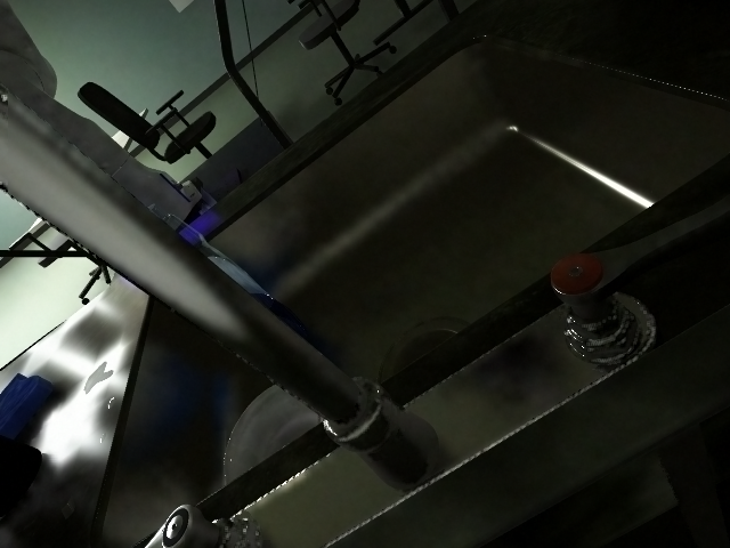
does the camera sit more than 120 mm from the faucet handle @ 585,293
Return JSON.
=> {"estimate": true}
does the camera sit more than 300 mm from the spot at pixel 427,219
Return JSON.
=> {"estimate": true}
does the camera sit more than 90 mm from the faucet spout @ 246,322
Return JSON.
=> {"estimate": true}
